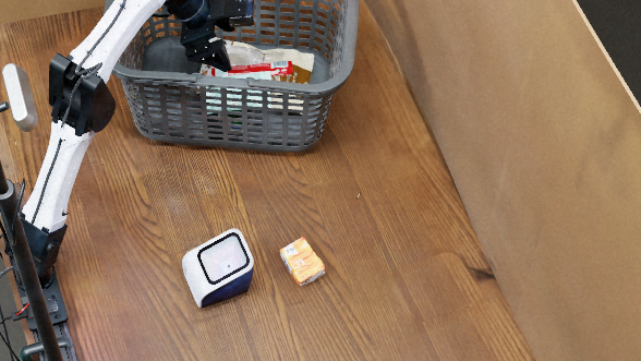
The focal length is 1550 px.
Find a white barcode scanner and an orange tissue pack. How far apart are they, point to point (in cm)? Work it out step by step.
White barcode scanner: pixel (231, 255), depth ≈ 268.7 cm
Orange tissue pack: pixel (306, 257), depth ≈ 270.6 cm
Offset across the image ≈ 13.2 cm
Depth offset = 270.6 − 268.7 = 1.9 cm
Distance = √(offset across the image² + depth offset²) = √(13.2² + 1.9²) = 13.3 cm
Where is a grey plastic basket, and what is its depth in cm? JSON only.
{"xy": [277, 131], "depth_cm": 285.4}
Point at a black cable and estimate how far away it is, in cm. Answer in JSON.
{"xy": [14, 221], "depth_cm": 179.8}
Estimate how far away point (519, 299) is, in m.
2.61
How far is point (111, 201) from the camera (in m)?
2.81
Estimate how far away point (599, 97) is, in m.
2.04
